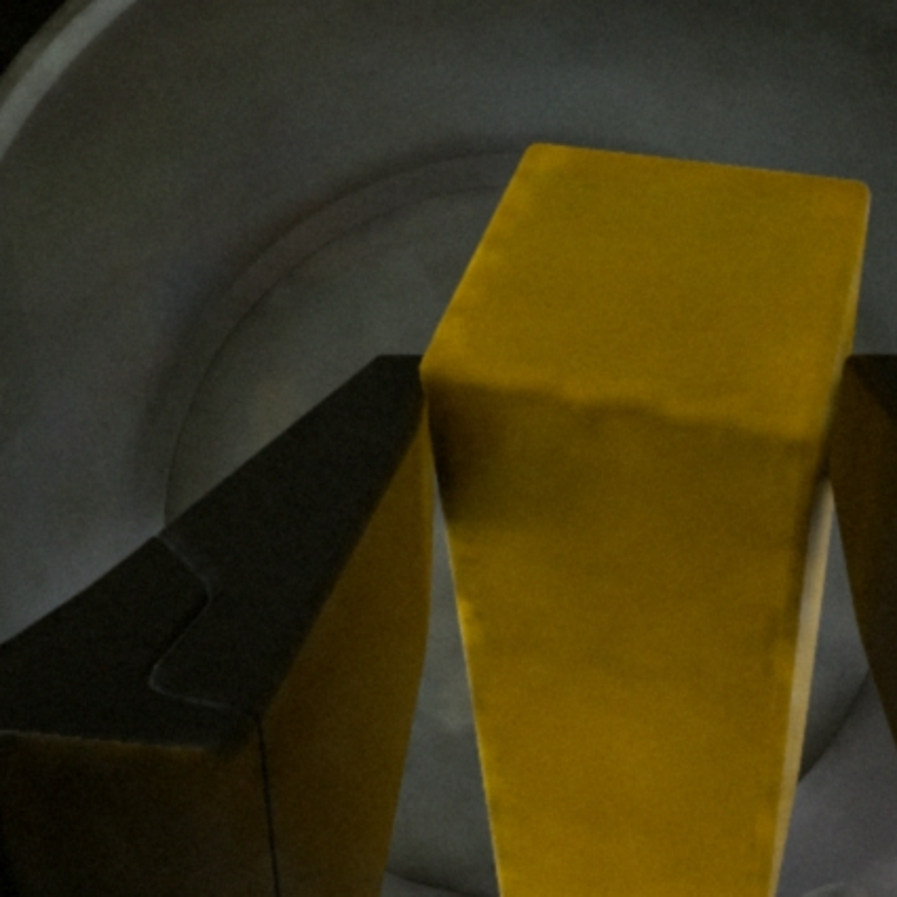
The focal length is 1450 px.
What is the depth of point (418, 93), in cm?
29.3
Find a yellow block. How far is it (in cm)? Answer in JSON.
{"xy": [682, 587], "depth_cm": 10.5}
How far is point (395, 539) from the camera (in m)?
0.09
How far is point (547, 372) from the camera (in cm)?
9.6
